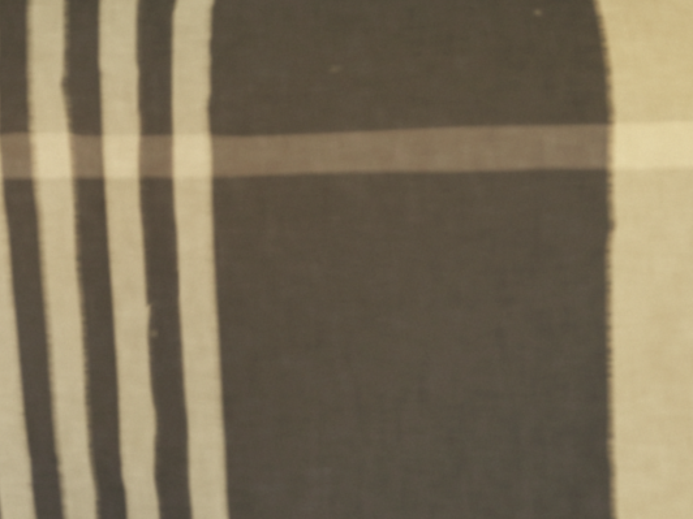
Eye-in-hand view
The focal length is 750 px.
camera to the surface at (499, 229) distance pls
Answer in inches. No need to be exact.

5 inches

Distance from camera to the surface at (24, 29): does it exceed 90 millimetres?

yes

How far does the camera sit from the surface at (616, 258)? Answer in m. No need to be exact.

0.12 metres

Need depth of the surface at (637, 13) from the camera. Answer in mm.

121 millimetres

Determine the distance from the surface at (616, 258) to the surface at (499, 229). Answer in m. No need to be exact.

0.02 metres

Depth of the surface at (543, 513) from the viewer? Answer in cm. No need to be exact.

12 centimetres

